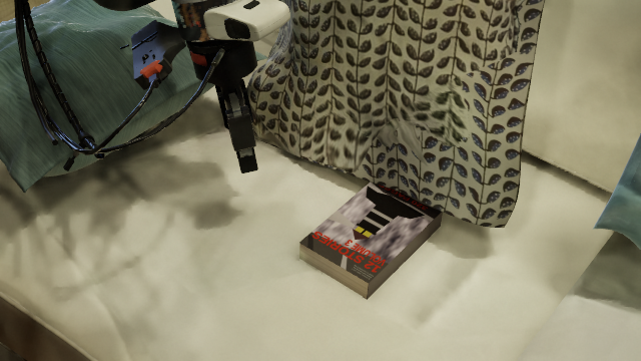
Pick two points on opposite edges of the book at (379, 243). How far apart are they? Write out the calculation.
Real size ≈ 10.9 cm
Edge pixels: (341, 205), (401, 265)
Size in the image = sqrt((401 - 341)^2 + (265 - 205)^2) = 85 px
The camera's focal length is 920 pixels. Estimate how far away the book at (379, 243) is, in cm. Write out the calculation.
Distance = focal length * real size / size in the image = 920 * 10.9 / 85 = 118.0 cm
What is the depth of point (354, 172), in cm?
121.7
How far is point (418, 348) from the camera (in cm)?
104.2
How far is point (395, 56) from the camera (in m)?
1.121
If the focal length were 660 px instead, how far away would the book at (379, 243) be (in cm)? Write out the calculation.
Distance = focal length * real size / size in the image = 660 * 10.9 / 85 = 84.6 cm
